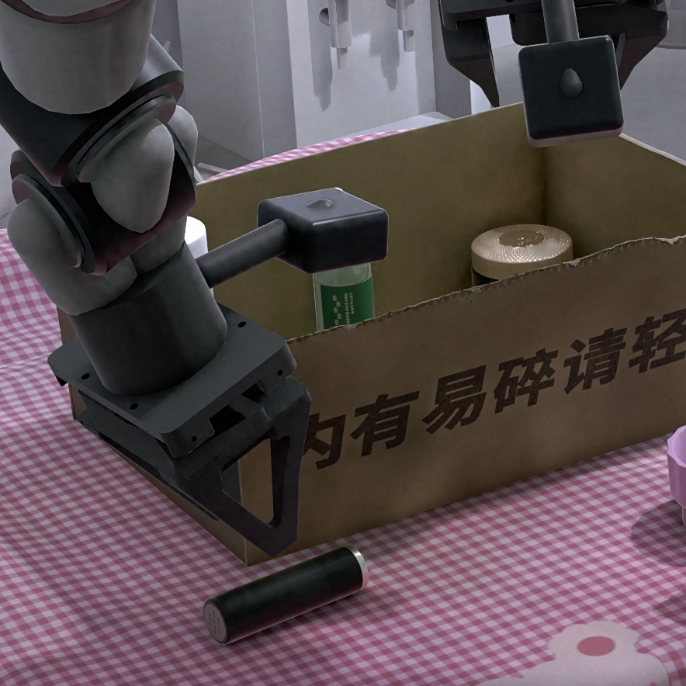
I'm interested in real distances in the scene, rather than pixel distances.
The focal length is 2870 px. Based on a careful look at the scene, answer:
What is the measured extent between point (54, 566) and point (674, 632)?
291 millimetres

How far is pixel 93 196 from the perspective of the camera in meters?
1.07

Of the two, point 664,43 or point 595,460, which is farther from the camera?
point 664,43

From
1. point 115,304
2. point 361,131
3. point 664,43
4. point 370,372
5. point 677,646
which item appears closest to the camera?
point 115,304

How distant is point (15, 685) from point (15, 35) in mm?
382

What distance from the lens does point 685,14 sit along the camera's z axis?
327.4cm

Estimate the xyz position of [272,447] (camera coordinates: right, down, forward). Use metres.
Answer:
(-0.029, 0.043, 1.192)

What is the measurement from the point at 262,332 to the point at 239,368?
22mm

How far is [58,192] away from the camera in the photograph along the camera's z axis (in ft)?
3.51

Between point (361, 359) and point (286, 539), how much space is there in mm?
112

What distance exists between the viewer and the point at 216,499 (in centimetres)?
116.6

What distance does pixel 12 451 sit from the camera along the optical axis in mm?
1432

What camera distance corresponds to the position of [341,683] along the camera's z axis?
1202mm

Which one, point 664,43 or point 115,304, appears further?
point 664,43

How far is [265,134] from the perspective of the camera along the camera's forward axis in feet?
9.80

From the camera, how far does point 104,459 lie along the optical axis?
55.76 inches

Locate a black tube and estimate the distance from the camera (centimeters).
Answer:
[346, 559], 126.0 centimeters

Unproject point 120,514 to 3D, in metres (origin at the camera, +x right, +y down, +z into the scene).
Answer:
(-0.106, 0.082, 1.359)
